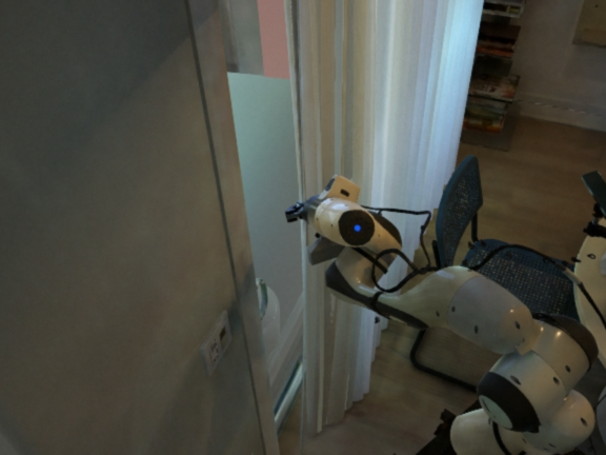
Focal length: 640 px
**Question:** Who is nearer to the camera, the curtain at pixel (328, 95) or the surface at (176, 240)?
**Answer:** the surface at (176, 240)

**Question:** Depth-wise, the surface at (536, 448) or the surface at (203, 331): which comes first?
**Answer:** the surface at (536, 448)

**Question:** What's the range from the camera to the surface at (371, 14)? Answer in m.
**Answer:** 1.37 m

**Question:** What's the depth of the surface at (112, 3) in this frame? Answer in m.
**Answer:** 0.83 m

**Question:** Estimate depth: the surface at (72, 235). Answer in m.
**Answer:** 0.87 m

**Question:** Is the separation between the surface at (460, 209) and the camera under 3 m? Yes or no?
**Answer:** yes

